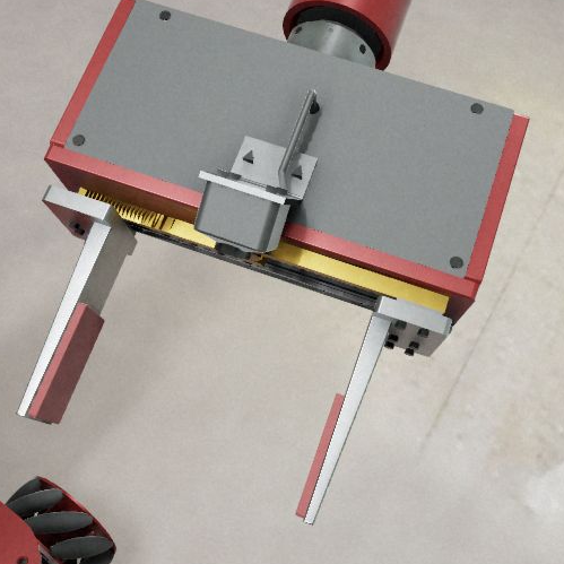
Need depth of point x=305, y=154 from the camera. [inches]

9.7 in

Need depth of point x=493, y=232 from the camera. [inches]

9.3 in

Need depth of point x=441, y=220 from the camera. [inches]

9.3 in

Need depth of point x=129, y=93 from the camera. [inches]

10.1 in

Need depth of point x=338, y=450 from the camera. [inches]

8.8 in

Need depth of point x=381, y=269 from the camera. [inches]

9.2 in

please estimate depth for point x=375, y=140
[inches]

9.7 in

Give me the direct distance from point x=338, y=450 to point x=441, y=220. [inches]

3.3 in

